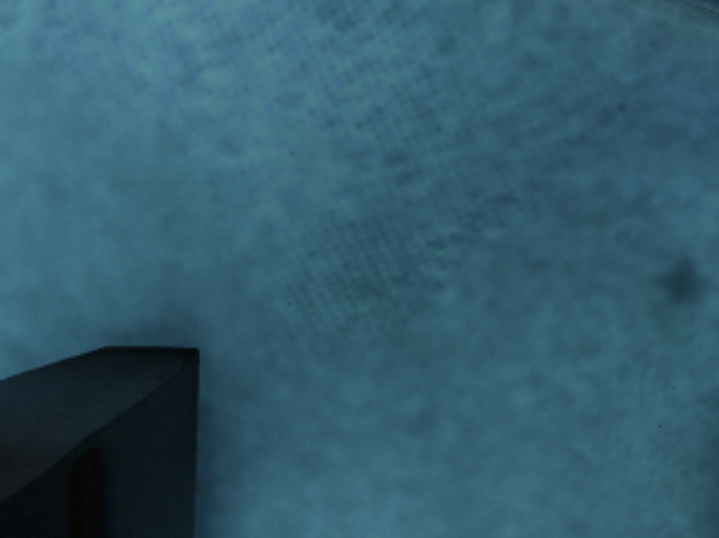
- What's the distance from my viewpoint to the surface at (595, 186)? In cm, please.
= 12.4
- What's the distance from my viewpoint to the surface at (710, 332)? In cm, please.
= 12.9
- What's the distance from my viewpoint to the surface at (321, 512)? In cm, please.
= 13.7
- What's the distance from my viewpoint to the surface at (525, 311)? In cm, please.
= 12.9
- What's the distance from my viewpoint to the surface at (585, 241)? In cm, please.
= 12.6
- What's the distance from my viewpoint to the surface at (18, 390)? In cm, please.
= 12.2
